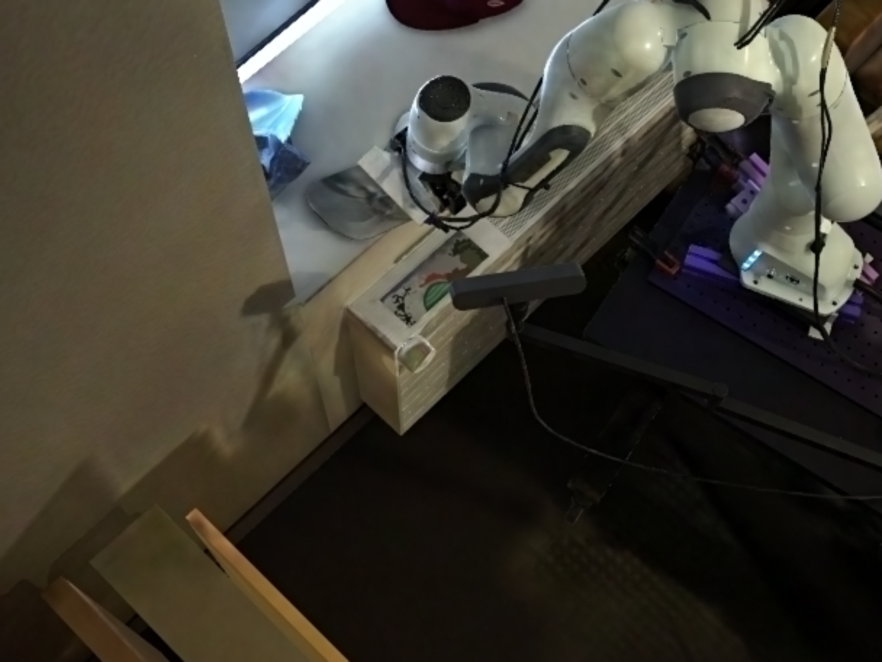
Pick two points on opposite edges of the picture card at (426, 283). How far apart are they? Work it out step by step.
Actual size ≈ 19.7 cm
Edge pixels: (394, 313), (474, 242)
Apparent size = √((474 - 394)² + (313 - 242)²) = 107 px
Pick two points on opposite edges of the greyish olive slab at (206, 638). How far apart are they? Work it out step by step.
Actual size ≈ 13.0 cm
Edge pixels: (183, 661), (248, 597)
Apparent size = √((248 - 183)² + (661 - 597)²) = 91 px
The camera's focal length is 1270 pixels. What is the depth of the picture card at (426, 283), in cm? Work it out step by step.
Depth = focal length · actual size / apparent size = 1270 · 19.7 / 107 = 233.8 cm
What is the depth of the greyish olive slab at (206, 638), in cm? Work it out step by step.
Depth = focal length · actual size / apparent size = 1270 · 13.0 / 91 = 181.4 cm
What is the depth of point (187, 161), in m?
1.512
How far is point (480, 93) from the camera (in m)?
1.761
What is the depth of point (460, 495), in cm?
273.9
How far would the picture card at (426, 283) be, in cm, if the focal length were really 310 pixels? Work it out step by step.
Depth = focal length · actual size / apparent size = 310 · 19.7 / 107 = 57.1 cm
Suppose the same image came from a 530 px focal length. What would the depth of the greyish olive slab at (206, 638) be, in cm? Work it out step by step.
Depth = focal length · actual size / apparent size = 530 · 13.0 / 91 = 75.7 cm
